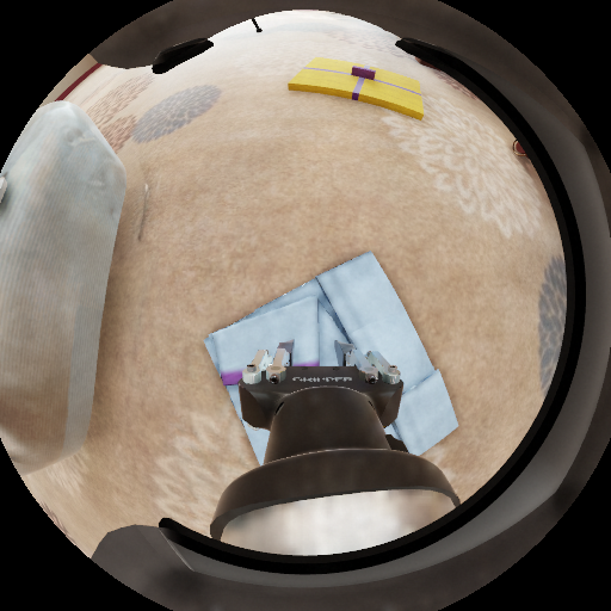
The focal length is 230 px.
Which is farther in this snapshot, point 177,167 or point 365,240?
point 177,167

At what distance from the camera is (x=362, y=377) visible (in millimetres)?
120

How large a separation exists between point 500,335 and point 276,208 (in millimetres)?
372

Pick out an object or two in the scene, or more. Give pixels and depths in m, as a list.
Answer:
- lid [369, 78]: 0.338 m

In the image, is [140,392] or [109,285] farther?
[109,285]

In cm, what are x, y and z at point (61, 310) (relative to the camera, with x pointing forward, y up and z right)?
(13.6, -0.5, -24.5)

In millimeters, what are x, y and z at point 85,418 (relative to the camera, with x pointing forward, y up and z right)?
(169, -143, -280)

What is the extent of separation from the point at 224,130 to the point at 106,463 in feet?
2.03

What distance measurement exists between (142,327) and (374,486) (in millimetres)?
319

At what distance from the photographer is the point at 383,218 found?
28.1 centimetres

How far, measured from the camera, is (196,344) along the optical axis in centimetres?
24.9

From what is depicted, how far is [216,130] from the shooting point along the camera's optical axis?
1.054 feet

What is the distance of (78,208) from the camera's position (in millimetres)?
137

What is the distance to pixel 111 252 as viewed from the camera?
21.2 centimetres

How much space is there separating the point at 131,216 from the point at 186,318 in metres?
0.22

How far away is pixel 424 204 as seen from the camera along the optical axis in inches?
11.34

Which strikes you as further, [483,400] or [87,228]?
[483,400]

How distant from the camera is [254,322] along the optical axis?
0.792 ft
